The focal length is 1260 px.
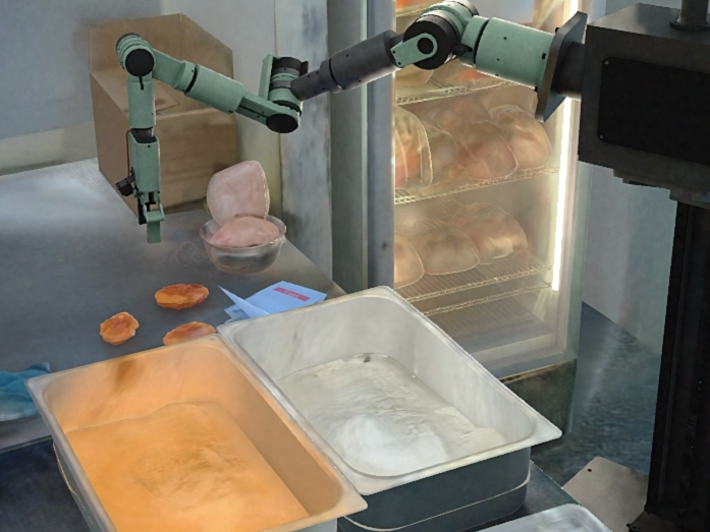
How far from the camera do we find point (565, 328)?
10.735 feet

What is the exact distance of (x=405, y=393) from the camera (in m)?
2.097

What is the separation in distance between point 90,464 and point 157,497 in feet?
0.489

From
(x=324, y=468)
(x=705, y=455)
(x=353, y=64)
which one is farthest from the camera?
(x=705, y=455)

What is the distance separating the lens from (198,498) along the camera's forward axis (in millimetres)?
1824

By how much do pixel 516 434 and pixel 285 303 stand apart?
66.9 centimetres

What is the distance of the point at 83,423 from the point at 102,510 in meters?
0.368

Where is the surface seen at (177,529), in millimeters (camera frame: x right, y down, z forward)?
(-249, 371, 1761)

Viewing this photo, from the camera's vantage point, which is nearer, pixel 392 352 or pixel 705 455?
pixel 392 352

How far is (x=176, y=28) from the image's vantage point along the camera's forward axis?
3.077 meters

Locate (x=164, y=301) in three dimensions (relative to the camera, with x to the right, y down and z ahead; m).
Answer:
(-0.371, 0.070, 2.438)

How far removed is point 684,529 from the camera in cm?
250.8

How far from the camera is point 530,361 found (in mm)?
3261

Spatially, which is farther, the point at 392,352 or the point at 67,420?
the point at 392,352

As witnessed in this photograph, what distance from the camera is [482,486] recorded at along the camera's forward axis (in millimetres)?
1795

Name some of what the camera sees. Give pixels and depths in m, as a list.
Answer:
- breading tray [259, 523]: 1.771 m
- flour tray [424, 483]: 1.738 m

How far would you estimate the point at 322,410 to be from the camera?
204.8 cm

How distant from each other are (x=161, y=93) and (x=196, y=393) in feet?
3.343
